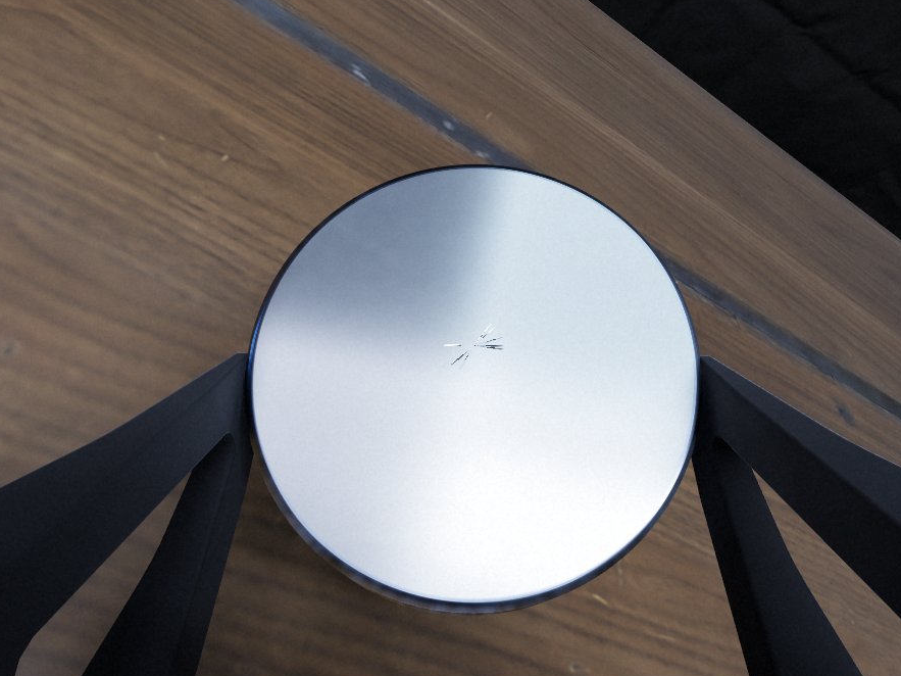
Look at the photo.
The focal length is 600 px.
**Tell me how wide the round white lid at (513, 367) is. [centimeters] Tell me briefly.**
The physical width of the round white lid at (513, 367) comes out to 8.2 cm.

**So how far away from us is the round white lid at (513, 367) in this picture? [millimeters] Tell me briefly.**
The round white lid at (513, 367) lies at roughly 108 mm from the camera.

